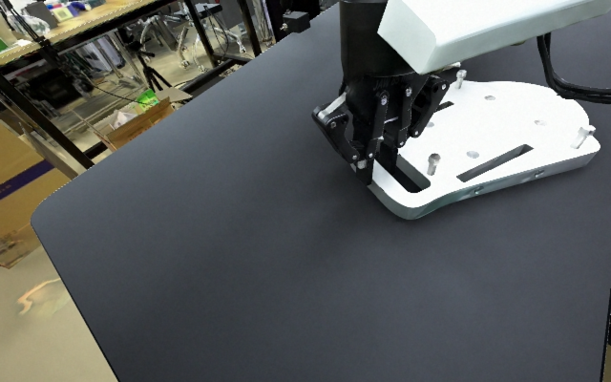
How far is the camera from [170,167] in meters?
0.44

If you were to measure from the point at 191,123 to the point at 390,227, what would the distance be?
1.422ft

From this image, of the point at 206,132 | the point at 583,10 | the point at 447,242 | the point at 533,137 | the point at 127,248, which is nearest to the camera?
the point at 583,10

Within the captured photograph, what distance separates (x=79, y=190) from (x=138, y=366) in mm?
348

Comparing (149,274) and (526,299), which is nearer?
(526,299)

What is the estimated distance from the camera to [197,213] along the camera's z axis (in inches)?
14.14

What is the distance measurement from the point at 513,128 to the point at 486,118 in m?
0.03

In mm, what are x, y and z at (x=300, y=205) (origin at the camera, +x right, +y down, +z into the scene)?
(-7, 18, 332)

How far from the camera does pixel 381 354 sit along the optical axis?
21.3cm

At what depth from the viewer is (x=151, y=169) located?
0.45m

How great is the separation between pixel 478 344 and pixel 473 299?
35 mm

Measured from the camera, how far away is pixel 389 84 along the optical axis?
0.22 m

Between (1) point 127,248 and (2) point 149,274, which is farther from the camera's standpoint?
(1) point 127,248

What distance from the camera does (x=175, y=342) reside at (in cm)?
25.2

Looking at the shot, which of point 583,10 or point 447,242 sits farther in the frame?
point 447,242

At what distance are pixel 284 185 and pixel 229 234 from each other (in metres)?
0.10

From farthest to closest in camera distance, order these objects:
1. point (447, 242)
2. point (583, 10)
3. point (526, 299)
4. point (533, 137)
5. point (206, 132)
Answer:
point (206, 132)
point (533, 137)
point (447, 242)
point (526, 299)
point (583, 10)

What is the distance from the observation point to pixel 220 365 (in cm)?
23.2

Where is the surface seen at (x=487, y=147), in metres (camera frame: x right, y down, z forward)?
(0.204, -0.049, 0.298)

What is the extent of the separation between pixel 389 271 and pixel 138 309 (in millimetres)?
264

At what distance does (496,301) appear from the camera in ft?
0.73

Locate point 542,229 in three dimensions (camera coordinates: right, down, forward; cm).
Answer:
(22.6, 3.7, 25.3)

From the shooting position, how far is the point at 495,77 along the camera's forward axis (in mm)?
425
